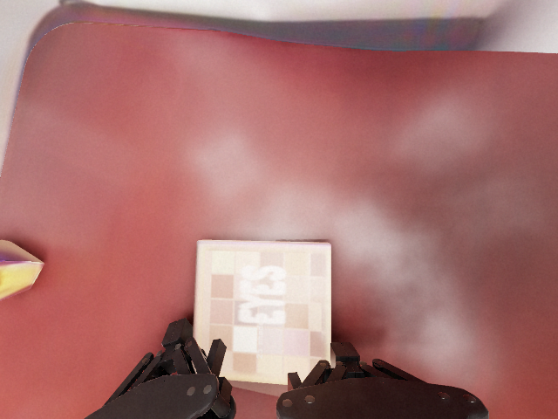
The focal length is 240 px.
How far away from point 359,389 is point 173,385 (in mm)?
102

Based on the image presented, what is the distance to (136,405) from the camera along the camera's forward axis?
5.31 inches

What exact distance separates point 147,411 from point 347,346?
0.400 feet

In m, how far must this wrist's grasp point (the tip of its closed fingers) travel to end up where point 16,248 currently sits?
0.286

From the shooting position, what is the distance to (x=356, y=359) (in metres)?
0.150

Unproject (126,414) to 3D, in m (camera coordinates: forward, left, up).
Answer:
(0.133, 0.083, -0.111)

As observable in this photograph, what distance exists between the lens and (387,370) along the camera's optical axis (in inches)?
5.40

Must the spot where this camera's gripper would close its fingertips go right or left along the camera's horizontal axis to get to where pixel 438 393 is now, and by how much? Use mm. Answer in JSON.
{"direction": "right", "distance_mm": 29}

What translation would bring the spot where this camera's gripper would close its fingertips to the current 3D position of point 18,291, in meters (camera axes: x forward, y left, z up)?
(0.035, 0.267, 0.032)

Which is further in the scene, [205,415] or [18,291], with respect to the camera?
[18,291]

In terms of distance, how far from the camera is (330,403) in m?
0.105

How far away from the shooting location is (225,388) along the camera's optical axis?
0.448 feet

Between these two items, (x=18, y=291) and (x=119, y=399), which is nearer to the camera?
(x=119, y=399)

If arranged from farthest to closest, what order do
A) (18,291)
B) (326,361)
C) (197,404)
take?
(18,291), (326,361), (197,404)

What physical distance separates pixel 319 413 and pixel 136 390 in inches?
4.41

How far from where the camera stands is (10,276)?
0.642 feet

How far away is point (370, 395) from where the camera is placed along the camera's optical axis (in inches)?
4.31

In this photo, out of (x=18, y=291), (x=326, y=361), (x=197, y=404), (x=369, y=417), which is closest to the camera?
(x=369, y=417)

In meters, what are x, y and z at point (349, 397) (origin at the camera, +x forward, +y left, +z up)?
(0.109, -0.031, -0.084)

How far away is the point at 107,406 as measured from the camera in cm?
14.1

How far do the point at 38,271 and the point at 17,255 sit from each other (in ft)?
0.075

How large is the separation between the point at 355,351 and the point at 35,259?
273 mm

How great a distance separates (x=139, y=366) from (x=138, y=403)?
0.034 m

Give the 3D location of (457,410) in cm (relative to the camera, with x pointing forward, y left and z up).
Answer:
(10.0, -7.3, -8.2)

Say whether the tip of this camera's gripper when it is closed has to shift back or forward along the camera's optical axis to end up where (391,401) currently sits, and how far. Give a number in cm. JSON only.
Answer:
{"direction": "back", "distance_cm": 6.8}

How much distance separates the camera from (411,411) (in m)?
0.100

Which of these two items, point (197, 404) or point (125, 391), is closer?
point (197, 404)
